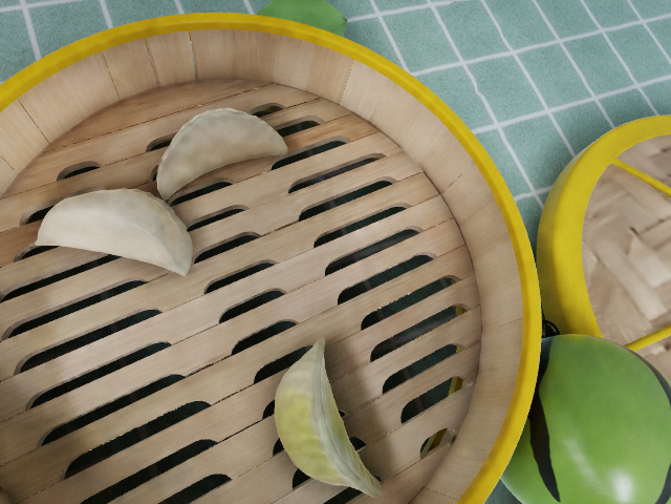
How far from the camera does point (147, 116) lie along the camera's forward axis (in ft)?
0.680

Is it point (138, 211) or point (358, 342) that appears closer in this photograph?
point (138, 211)

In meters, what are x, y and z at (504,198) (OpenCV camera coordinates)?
(0.067, -0.021, 0.181)

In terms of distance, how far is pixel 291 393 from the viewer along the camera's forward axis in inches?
6.53

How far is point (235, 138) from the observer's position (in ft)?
0.633

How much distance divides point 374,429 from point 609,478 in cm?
8.1

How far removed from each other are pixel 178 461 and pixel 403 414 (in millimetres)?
100

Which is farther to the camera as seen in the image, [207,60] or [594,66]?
[594,66]

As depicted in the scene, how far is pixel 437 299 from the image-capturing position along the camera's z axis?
204mm

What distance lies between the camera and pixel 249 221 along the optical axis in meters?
0.200

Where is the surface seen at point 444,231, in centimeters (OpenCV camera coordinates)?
(5.1, -1.0, 21.6)

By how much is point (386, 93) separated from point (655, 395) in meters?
0.157

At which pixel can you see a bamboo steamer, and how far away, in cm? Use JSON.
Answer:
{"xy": [80, 95], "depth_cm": 18.9}

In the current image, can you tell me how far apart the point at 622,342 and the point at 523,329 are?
8.9cm

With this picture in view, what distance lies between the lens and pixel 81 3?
0.254 m

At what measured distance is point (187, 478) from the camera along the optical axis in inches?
6.47

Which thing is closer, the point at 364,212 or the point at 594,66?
the point at 364,212

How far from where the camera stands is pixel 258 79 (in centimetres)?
22.2
